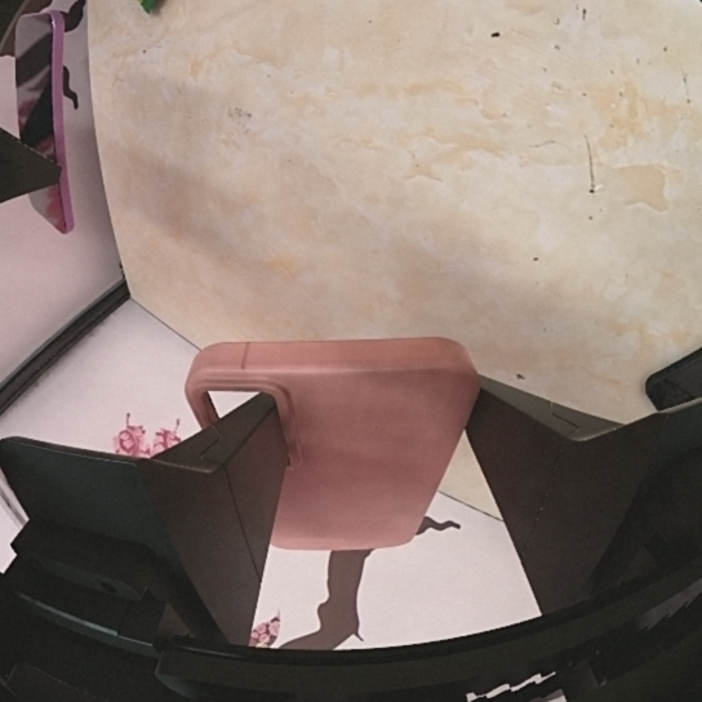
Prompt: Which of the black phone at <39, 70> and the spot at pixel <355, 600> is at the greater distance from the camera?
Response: The spot at pixel <355, 600>.

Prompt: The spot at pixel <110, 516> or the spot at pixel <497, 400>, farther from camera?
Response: The spot at pixel <497, 400>.

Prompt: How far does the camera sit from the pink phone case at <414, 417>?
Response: Roughly 9.6 centimetres.

